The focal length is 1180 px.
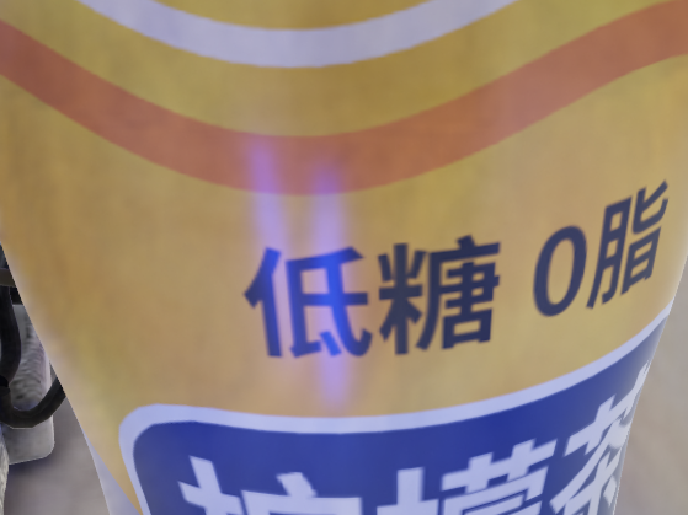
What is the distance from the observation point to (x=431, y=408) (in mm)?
91

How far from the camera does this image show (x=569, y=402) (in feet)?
0.319

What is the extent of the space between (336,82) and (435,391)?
2.7cm

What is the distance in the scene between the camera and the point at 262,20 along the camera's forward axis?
0.075 metres

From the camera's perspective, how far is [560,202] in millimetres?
84

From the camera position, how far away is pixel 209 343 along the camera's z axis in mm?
89

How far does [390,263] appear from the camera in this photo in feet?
0.272

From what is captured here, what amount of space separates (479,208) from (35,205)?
0.034m

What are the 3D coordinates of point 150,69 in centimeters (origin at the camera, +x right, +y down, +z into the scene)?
(-1.3, -1.2, 7.8)

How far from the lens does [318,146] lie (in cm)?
7.8

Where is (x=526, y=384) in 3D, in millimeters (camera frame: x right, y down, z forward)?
(14, 10, 93)

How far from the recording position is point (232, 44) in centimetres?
7.6

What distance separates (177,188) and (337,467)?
2.7 cm

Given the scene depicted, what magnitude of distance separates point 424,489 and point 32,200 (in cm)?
3.8

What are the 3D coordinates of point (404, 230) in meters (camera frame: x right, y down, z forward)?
(0.004, -0.002, 0.082)

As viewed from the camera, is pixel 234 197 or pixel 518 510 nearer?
pixel 234 197

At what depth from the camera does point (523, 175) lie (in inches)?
3.21

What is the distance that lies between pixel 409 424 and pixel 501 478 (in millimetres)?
12
